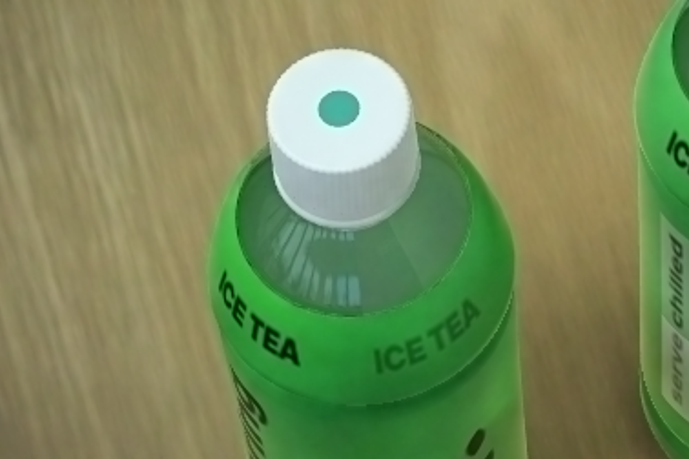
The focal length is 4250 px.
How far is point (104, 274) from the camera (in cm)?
108.5
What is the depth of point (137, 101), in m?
1.11
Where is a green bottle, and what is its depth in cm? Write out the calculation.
Location: (336, 458)
Edge pixels: (237, 412), (520, 373)
Apparent size = √((520 - 237)² + (412 - 373)²) = 286 px
True size ≈ 6.4 cm
Distance from the camera = focal length · true size / apparent size = 4250 · 6.4 / 286 = 95.1 cm
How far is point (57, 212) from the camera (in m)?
1.09
